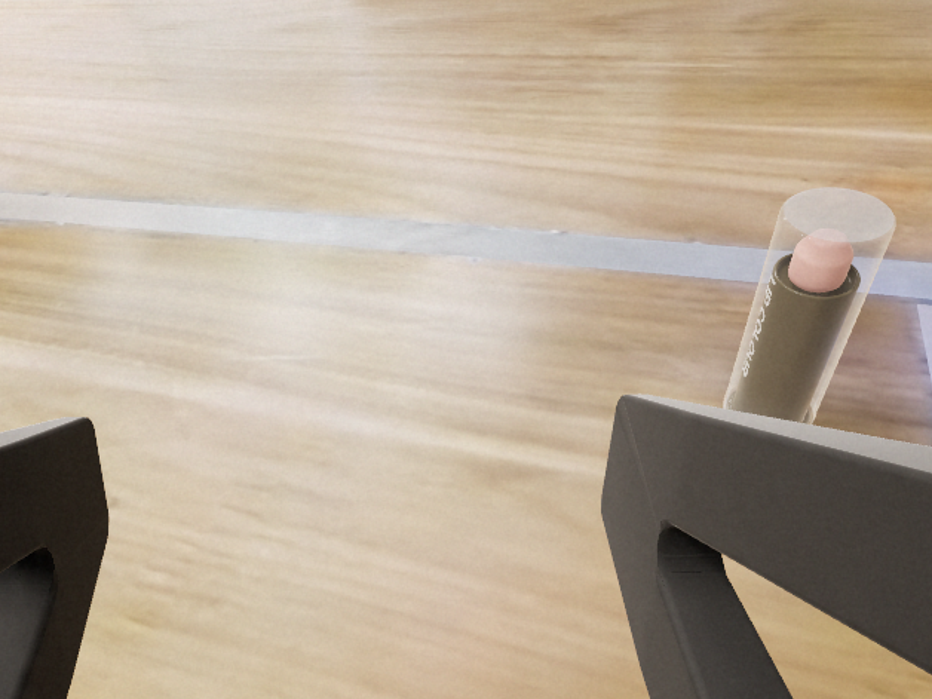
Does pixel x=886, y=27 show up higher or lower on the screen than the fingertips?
Higher.
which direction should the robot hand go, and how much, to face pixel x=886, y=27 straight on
Right 9.2 in, then up 1.4 in.
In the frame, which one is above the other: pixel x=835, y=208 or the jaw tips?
Pixel x=835, y=208.
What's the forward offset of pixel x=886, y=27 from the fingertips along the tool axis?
About 11.9 in.
